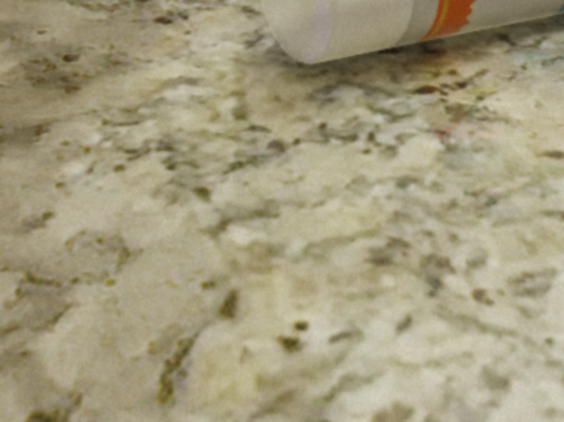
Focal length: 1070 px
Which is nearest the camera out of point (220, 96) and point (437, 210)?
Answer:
Point (437, 210)
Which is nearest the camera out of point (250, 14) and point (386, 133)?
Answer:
Point (386, 133)
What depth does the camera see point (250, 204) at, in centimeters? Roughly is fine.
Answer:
21 cm
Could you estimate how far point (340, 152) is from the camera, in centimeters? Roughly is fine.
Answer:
23 cm
